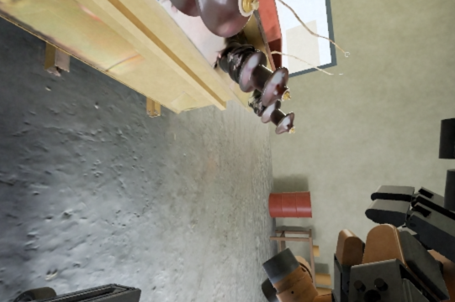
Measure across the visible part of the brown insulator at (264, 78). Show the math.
Actual span: about 17.2 cm
Edges: (241, 63), (285, 93)
Apparent span = sqrt((285 - 241)^2 + (93 - 63)^2) = 53 px
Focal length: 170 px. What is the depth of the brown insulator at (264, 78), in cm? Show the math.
Depth = focal length * actual span / apparent span = 170 * 17.2 / 53 = 55.2 cm
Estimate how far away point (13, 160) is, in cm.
56.1
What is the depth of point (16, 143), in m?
0.568
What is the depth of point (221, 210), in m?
1.812
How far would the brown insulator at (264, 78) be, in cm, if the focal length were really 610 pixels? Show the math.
Depth = focal length * actual span / apparent span = 610 * 17.2 / 53 = 198.0 cm
